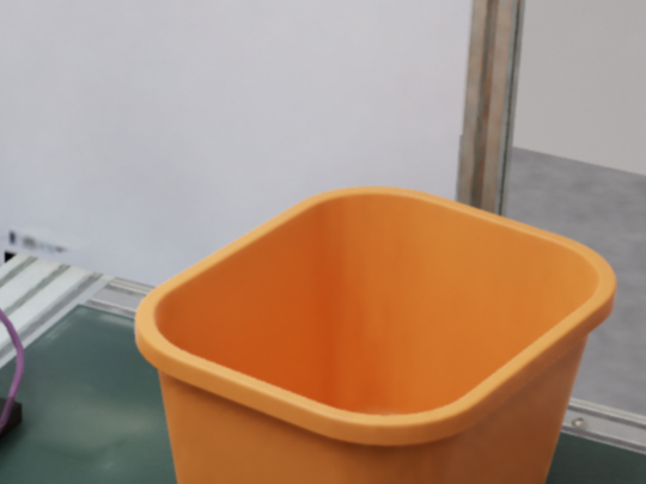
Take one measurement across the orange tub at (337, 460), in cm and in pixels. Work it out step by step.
Physical size ≈ 30.1 cm
Edge pixels: (138, 305), (550, 464)
Size in the image = √((550 - 138)² + (464 - 305)²) = 442 px
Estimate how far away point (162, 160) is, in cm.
184.4
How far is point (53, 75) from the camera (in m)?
1.849
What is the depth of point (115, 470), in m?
1.660
